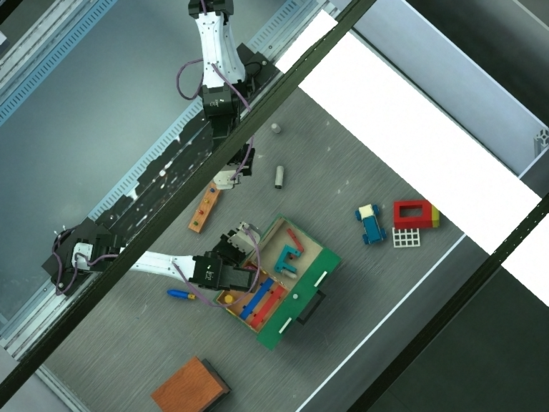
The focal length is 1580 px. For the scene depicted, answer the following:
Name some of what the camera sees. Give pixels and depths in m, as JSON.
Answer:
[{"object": "red rectangular block", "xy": [428, 216], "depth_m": 3.978}]

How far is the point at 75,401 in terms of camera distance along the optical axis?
416.2 cm

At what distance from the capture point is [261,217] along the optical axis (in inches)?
161.57

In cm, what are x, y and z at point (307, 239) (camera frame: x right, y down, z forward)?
(8.5, 8.5, 406.9)

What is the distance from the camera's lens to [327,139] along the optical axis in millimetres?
4105

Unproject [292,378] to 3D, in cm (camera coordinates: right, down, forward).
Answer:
(4.6, 43.7, 402.8)

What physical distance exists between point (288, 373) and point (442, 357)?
32.99 inches

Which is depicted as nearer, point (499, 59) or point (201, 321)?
point (499, 59)

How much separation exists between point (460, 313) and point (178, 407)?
3.755 feet

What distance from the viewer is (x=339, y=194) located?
4078 mm

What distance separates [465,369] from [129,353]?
1123mm

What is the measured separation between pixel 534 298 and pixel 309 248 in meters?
0.952

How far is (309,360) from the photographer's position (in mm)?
4027

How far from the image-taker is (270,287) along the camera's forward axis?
4.007m

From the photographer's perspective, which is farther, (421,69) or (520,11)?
(421,69)

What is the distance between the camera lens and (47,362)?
4143 mm

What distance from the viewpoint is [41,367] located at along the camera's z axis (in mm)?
4192

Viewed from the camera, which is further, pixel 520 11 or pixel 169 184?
pixel 169 184
